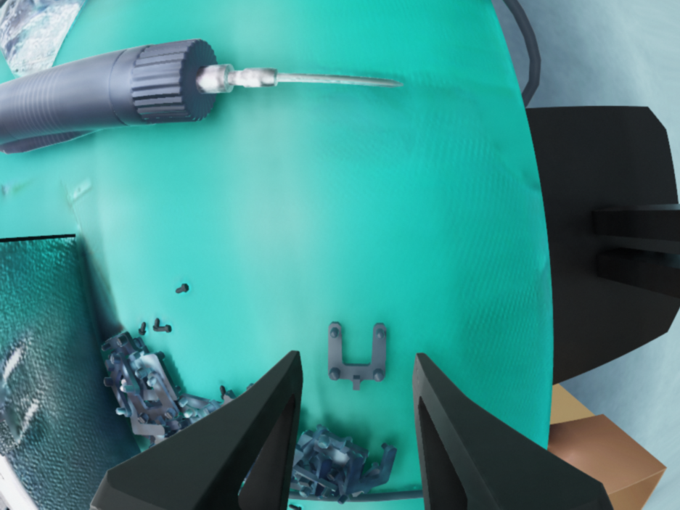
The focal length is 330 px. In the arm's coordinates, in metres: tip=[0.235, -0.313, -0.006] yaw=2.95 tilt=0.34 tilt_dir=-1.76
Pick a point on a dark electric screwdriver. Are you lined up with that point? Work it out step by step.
Dark electric screwdriver: pixel (98, 99)
Spot straight below the gripper: (358, 348)
Gap right in the image ≈ -0.100 m
Gap up in the image ≈ 0.095 m
Image right, in the arm's axes = (cos(yaw), sin(yaw)) = (cos(2.95), sin(2.95)) = (-0.982, 0.190)
Image up, in the arm's axes = (-sin(yaw), cos(yaw)) = (-0.190, -0.982)
Move = gap right × image right + gap up × image up = -0.100 × (-0.982, 0.190) + 0.095 × (-0.190, -0.982) = (0.080, -0.112) m
New position = tip + move = (0.235, -0.313) + (0.080, -0.112) = (0.315, -0.425) m
Distance to move = √(0.080² + (-0.112)²) = 0.138 m
Lined up (within 0.02 m)? 0.138 ≥ 0.02, so no
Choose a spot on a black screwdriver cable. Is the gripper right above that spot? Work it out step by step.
Black screwdriver cable: pixel (528, 29)
Spot straight below the gripper: (358, 348)
Gap right in the image ≈ 0.073 m
Gap up in the image ≈ 0.137 m
Image right, in the arm's axes = (cos(yaw), sin(yaw)) = (cos(2.95), sin(2.95)) = (-0.982, 0.190)
Image up, in the arm's axes = (-sin(yaw), cos(yaw)) = (-0.190, -0.982)
Move = gap right × image right + gap up × image up = 0.073 × (-0.982, 0.190) + 0.137 × (-0.190, -0.982) = (-0.098, -0.121) m
New position = tip + move = (0.235, -0.313) + (-0.098, -0.121) = (0.137, -0.434) m
Distance to move = √((-0.098)² + (-0.121)²) = 0.156 m
Lined up (within 0.02 m)? 0.156 ≥ 0.02, so no
